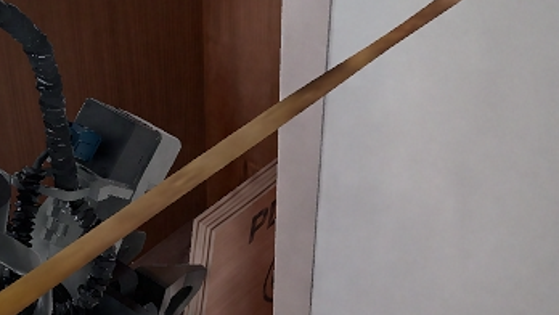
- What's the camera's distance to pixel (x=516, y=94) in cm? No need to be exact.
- 40cm
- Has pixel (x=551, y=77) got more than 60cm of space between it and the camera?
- No
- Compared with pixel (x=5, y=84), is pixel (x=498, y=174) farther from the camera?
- No
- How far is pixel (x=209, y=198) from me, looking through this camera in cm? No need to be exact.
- 103cm
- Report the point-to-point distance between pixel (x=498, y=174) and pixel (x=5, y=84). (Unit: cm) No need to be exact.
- 45cm
